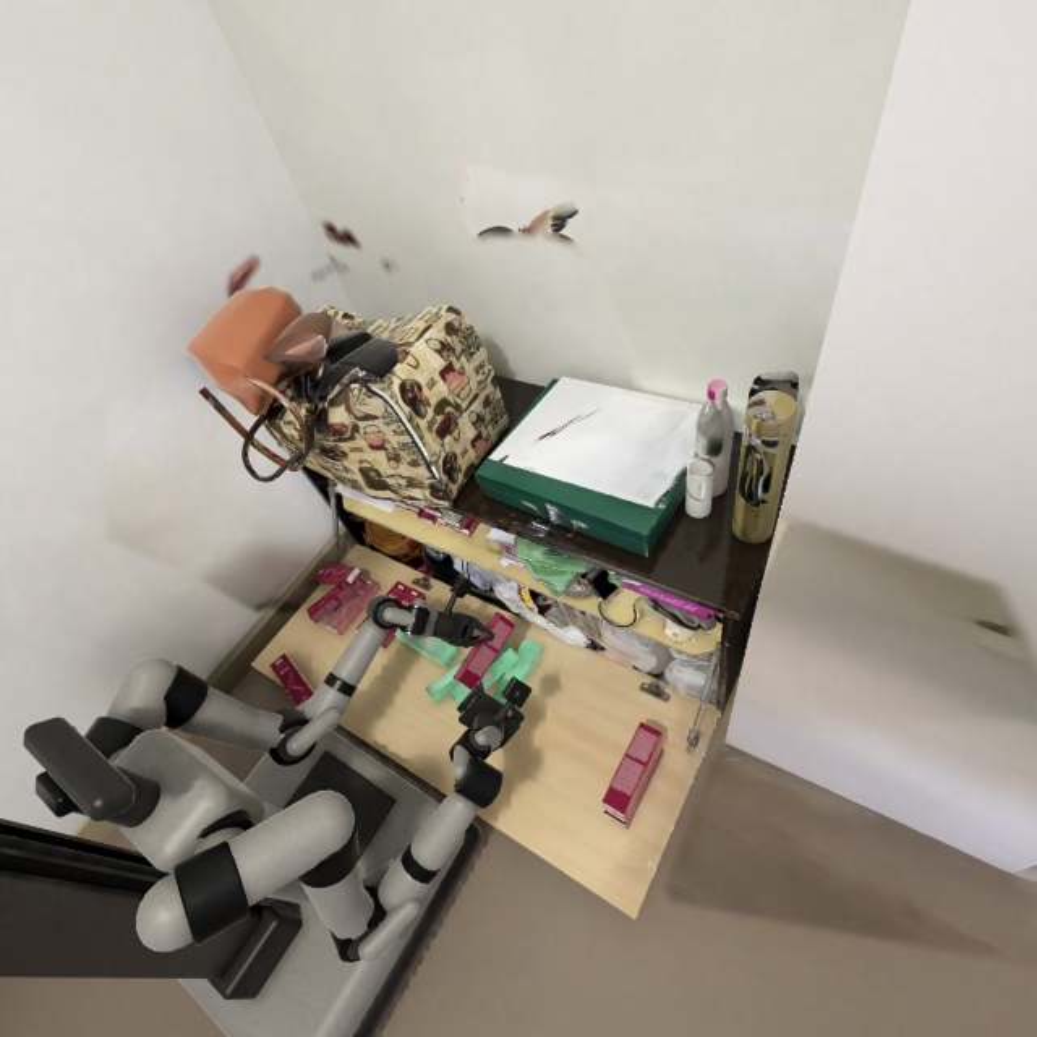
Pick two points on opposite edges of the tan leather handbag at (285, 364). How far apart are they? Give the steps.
True span ≈ 21.4 cm
Edge pixels: (241, 403), (334, 322)
Apparent span = √((334 - 241)² + (403 - 322)²) = 123 px
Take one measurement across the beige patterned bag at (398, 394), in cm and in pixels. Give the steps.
True span ≈ 40.0 cm
Edge pixels: (354, 489), (441, 304)
Apparent span = √((441 - 354)² + (489 - 304)²) = 204 px
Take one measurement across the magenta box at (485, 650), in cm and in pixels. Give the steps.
True span ≈ 17.3 cm
Edge pixels: (462, 685), (507, 617)
Apparent span = √((507 - 462)² + (685 - 617)²) = 82 px
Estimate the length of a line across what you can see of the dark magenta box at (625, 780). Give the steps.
True span ≈ 17.4 cm
Edge pixels: (612, 811), (651, 727)
Apparent span = √((651 - 612)² + (811 - 727)²) = 93 px
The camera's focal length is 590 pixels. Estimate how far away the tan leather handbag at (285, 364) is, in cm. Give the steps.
Distance from the camera = focal length × true span / apparent span = 590 × 21.4 / 123 = 102.7 cm
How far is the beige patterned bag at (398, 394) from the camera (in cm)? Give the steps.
Distance from the camera = focal length × true span / apparent span = 590 × 40.0 / 204 = 115.7 cm
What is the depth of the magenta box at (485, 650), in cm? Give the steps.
Distance from the camera = focal length × true span / apparent span = 590 × 17.3 / 82 = 124.5 cm
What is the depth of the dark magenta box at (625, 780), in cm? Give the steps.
Distance from the camera = focal length × true span / apparent span = 590 × 17.4 / 93 = 110.4 cm
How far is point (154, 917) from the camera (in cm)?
67.3
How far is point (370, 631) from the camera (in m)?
1.165
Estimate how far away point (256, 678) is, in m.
1.614
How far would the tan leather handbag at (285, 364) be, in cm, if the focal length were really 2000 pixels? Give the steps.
Distance from the camera = focal length × true span / apparent span = 2000 × 21.4 / 123 = 348.0 cm
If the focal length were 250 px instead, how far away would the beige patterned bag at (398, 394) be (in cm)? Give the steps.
Distance from the camera = focal length × true span / apparent span = 250 × 40.0 / 204 = 49.0 cm
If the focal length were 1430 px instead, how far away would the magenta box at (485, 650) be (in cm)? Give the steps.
Distance from the camera = focal length × true span / apparent span = 1430 × 17.3 / 82 = 301.7 cm
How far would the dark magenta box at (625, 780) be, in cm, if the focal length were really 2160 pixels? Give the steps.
Distance from the camera = focal length × true span / apparent span = 2160 × 17.4 / 93 = 404.1 cm
